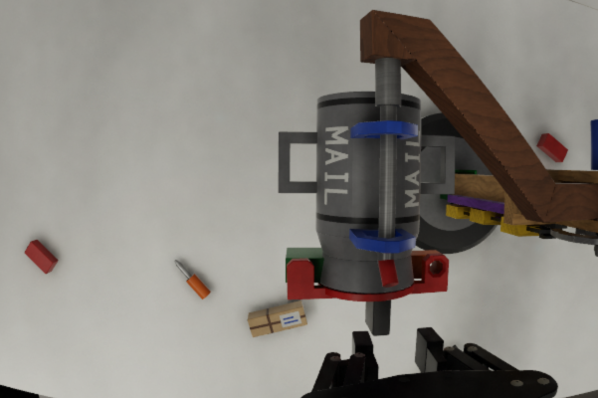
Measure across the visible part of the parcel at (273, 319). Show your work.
Physical span ≈ 6.4 cm
Opposite edges: (248, 325), (304, 312)
Span in the image = √((304 - 248)² + (325 - 312)²) = 57 px
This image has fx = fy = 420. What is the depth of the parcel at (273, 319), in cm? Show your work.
Depth = focal length · physical span / span in the image = 420 · 6.4 / 57 = 47.2 cm
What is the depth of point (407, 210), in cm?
20.3
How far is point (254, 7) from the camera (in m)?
0.451
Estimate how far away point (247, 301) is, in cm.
47.3
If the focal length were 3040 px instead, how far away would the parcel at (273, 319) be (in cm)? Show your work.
Depth = focal length · physical span / span in the image = 3040 · 6.4 / 57 = 341.3 cm
